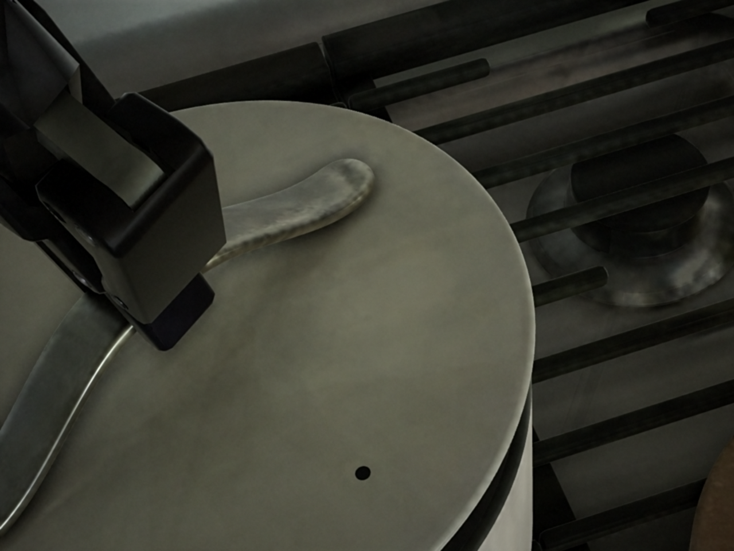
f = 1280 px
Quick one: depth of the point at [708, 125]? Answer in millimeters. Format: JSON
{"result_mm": 653}
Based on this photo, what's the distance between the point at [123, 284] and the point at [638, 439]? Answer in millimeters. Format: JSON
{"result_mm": 337}
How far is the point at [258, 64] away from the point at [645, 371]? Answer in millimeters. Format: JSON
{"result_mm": 239}
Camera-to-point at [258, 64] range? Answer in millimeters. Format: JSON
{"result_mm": 631}
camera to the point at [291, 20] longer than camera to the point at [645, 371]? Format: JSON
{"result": true}
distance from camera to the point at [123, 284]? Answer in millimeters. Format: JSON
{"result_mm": 253}
